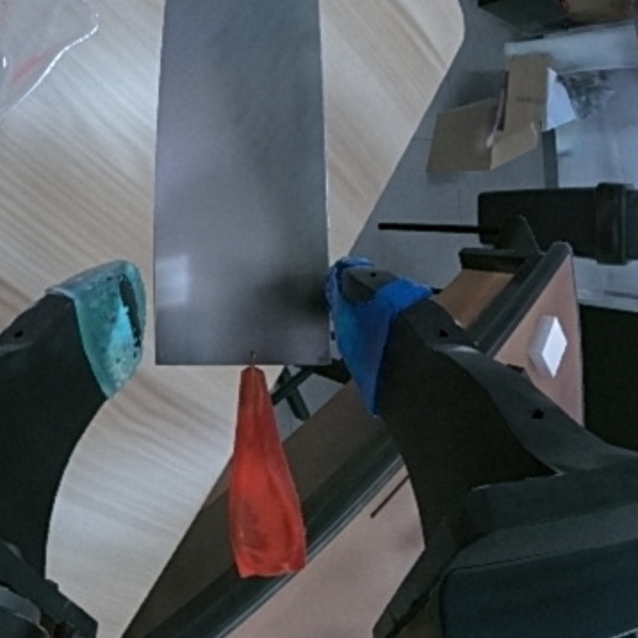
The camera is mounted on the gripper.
Query: Identify the one closer to the camera: the point at 27,145 or the flat grey metal utensil located at 262,8.
Options: the flat grey metal utensil located at 262,8 | the point at 27,145
Result: the flat grey metal utensil located at 262,8
Query: From this vantage point, how far off is the white rectangular block located at 540,346?
Options: 48.6cm | 25.7cm
Result: 48.6cm
Query: Work out how far the point at 519,318 is from the camera's viewpoint.
Options: 96.8cm | 22.8cm | 47.0cm
Result: 47.0cm
Query: Based on this photo, what's the distance between the point at 27,145 and the flat grey metal utensil located at 262,8?
Options: 61.7cm | 6.5cm | 29.1cm | 13.8cm
Result: 13.8cm
Query: how far behind the point at 430,350, depth-wise, is the point at 501,138?
Options: 202.0cm | 81.7cm | 317.6cm | 128.4cm
Result: 128.4cm
Query: If I'm looking through this camera, how far away is the point at 248,171?
Options: 19.4cm | 12.0cm
Result: 12.0cm
